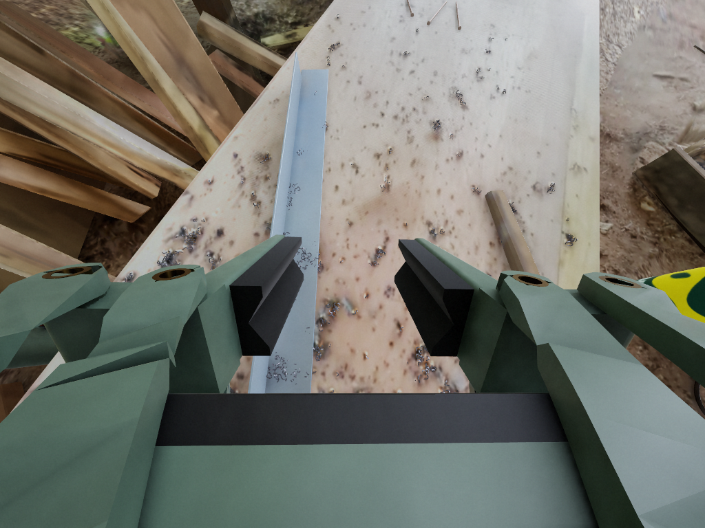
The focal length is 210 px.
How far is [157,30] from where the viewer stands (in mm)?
306

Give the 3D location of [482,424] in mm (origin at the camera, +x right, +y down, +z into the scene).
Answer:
(13, 16, 22)

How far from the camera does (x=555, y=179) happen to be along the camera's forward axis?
203mm

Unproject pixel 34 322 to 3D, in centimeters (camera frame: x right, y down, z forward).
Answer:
(-4.4, 0.8, 3.0)

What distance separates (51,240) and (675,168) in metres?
1.758

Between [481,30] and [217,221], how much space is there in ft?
1.321

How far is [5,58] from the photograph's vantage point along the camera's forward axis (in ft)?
1.337

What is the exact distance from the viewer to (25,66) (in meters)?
0.424

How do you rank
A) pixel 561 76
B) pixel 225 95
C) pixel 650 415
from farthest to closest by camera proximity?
pixel 225 95
pixel 561 76
pixel 650 415

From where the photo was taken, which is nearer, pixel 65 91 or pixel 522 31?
pixel 522 31

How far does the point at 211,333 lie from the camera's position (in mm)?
44

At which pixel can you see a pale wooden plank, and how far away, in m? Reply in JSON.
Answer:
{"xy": [142, 157], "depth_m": 0.514}

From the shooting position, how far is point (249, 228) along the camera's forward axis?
0.179m

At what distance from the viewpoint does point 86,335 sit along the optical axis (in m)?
0.040

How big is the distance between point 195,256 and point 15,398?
725 mm

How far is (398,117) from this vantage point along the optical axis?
0.740ft

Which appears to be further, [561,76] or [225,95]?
[225,95]

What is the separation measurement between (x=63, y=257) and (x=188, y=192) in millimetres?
468

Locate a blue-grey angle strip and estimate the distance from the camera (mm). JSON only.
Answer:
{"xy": [292, 339], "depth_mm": 149}

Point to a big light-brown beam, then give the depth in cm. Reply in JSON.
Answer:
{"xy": [188, 54], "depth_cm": 33.6}
